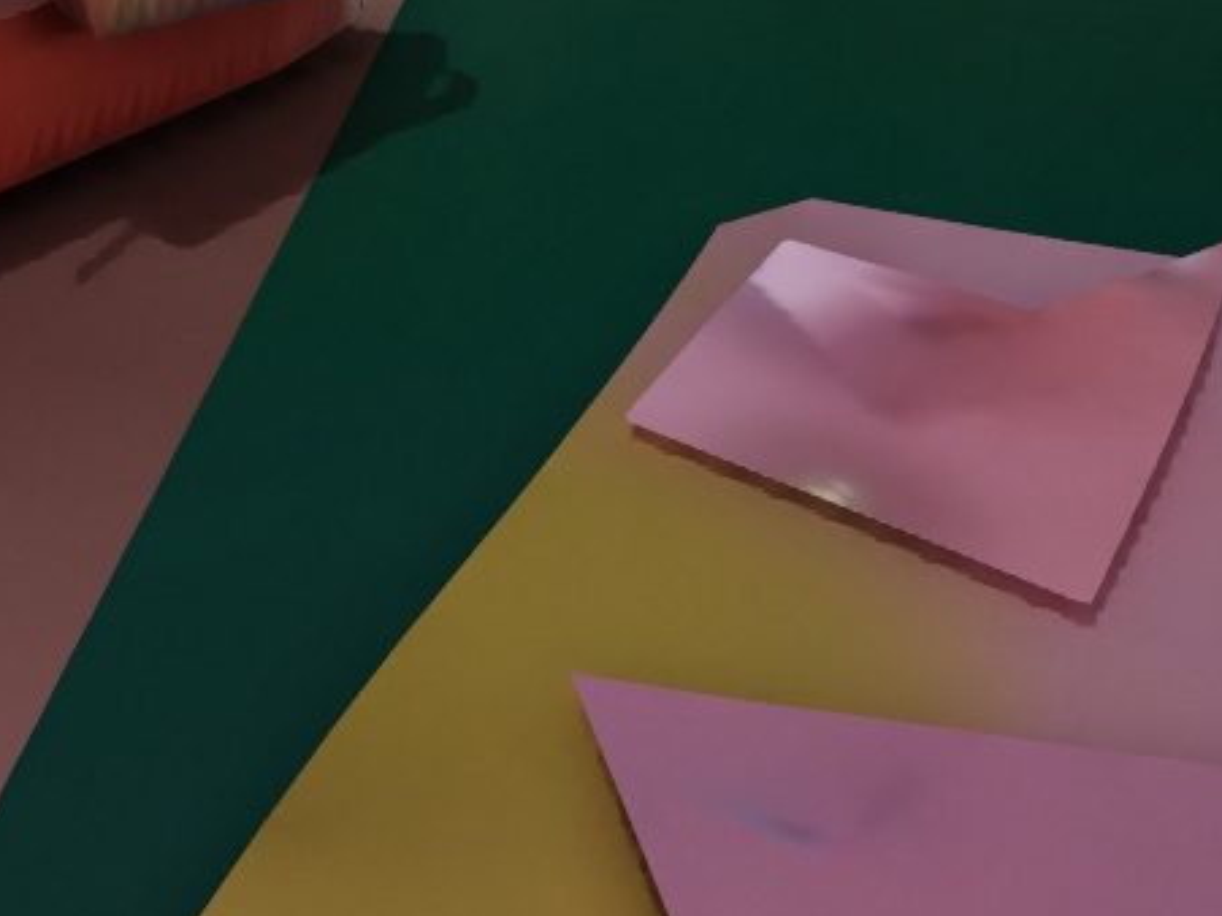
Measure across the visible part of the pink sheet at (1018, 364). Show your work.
Real size ≈ 6.2 cm
Endpoints: (763, 263), (1172, 426)
Size in pixels = √((1172 - 763)² + (426 - 263)²) = 440 px
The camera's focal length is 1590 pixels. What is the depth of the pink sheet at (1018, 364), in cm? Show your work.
Distance = focal length · real size / size in pixels = 1590 · 6.2 / 440 = 22.4 cm
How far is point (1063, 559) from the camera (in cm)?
18.6
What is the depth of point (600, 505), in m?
0.195
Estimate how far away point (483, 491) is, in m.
0.202
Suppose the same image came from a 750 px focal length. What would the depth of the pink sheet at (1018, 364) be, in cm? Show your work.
Distance = focal length · real size / size in pixels = 750 · 6.2 / 440 = 10.6 cm
